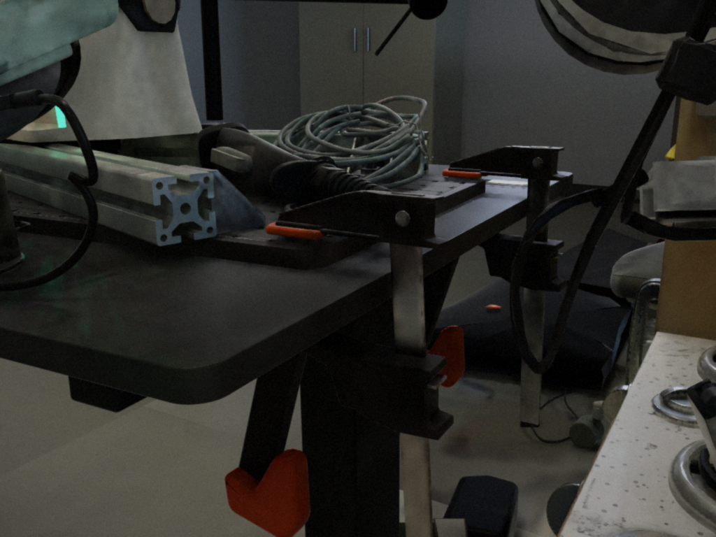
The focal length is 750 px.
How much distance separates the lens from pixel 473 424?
1757 millimetres

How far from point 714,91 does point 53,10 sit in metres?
0.329

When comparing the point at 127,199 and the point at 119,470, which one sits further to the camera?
the point at 119,470

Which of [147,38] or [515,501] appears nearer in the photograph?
[147,38]

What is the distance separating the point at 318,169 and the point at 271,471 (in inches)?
7.94

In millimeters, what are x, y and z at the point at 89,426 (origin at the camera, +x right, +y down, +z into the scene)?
(-625, 369, 1745)

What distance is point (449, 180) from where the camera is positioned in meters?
0.660

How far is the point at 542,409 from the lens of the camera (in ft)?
6.023

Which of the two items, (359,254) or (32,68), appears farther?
(359,254)

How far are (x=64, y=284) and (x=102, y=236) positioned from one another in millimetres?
97

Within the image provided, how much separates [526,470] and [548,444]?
13.3 cm

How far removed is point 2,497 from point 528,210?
50.29 inches

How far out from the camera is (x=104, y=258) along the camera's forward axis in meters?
0.453

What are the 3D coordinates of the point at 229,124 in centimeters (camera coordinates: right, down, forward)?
(-11.0, -12.4, 64.4)

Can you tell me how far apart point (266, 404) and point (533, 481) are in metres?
1.175

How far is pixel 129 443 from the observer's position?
166.8cm

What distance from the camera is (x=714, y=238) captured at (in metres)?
0.278

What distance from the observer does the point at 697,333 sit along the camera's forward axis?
72.5 centimetres

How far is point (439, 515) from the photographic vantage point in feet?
4.601

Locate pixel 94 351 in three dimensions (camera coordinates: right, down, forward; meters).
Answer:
(-0.108, 0.034, 0.307)

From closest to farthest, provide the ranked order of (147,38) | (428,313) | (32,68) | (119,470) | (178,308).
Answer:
1. (178,308)
2. (32,68)
3. (147,38)
4. (428,313)
5. (119,470)

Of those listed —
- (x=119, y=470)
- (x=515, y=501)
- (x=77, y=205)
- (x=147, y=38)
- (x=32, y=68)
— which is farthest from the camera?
(x=119, y=470)

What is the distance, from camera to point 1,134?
1.301 ft
